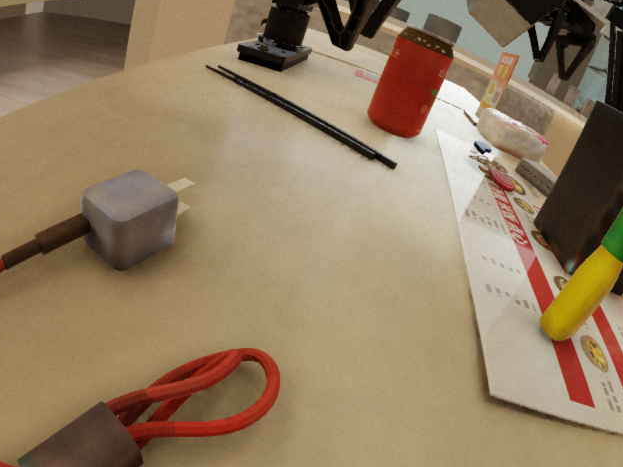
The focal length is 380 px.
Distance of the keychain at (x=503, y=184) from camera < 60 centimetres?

yep

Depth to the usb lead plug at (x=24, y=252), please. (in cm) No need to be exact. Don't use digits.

eleven centimetres

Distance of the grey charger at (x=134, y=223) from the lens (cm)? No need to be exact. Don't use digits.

twelve centimetres

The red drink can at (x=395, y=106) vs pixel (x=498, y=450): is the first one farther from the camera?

yep

